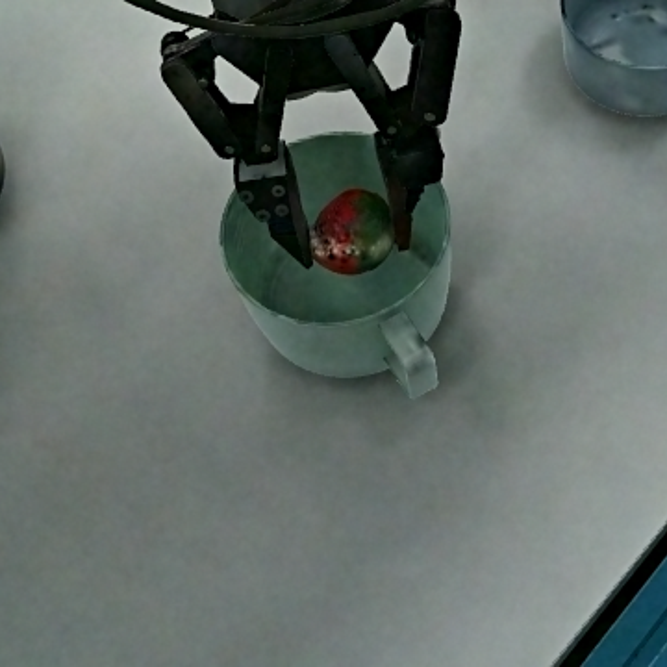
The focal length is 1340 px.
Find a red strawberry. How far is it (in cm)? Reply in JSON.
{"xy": [349, 245], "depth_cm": 67.6}
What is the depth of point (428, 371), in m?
0.693
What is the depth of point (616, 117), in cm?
83.3
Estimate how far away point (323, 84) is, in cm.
61.8
